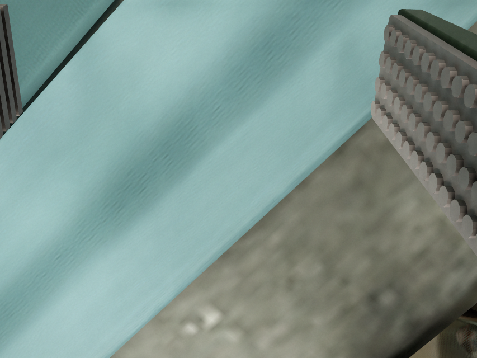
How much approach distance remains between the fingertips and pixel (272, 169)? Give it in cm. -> Roughly 5.9 centimetres.
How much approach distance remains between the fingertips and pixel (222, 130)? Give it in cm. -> Roughly 5.6 centimetres.
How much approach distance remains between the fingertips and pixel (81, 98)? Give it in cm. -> Roughly 5.0 centimetres.
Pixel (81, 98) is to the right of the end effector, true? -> nope
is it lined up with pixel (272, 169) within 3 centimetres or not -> nope
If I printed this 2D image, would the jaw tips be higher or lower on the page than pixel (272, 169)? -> Higher.
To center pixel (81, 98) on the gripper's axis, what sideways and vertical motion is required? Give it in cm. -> 3.8 centimetres to the left, 2.7 centimetres down.
